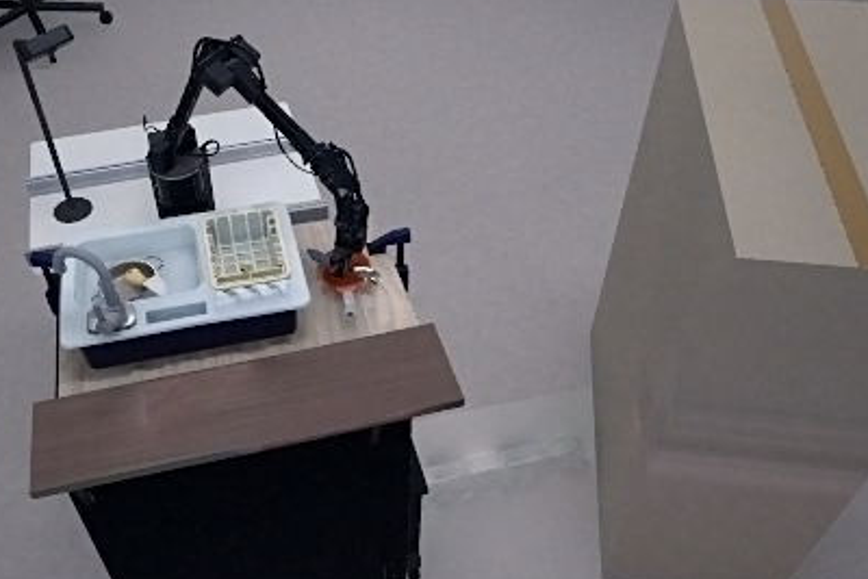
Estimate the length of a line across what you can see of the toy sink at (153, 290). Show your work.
True span ≈ 38.9 cm
Opposite edges: (61, 306), (301, 266)
Span in pixels = √((301 − 61)² + (306 − 266)²) = 243 px
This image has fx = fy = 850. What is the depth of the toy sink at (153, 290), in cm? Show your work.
Distance from the camera = focal length × true span ÷ span in pixels = 850 × 38.9 ÷ 243 = 136.1 cm
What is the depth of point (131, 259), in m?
1.505
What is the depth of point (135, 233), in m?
1.476
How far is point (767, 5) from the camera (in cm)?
163.9
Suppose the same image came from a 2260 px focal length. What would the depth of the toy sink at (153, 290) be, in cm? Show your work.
Distance from the camera = focal length × true span ÷ span in pixels = 2260 × 38.9 ÷ 243 = 361.8 cm
